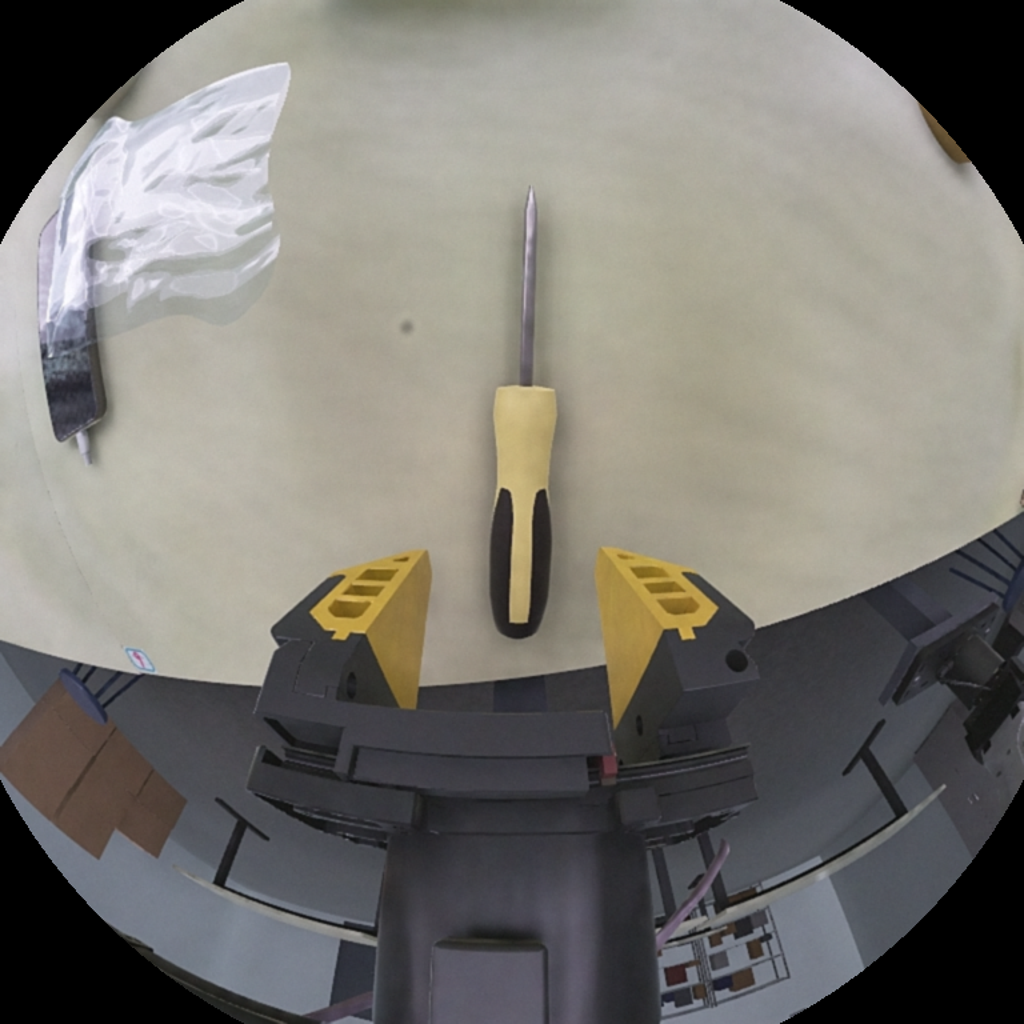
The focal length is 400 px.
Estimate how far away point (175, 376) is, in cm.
14.2
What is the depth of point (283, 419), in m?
0.154
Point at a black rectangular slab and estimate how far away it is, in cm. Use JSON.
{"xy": [88, 398], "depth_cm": 13.1}
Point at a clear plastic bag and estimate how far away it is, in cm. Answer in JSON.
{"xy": [194, 228], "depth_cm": 10.8}
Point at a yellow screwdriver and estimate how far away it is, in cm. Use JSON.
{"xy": [514, 519], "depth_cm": 14.9}
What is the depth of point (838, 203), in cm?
10.8
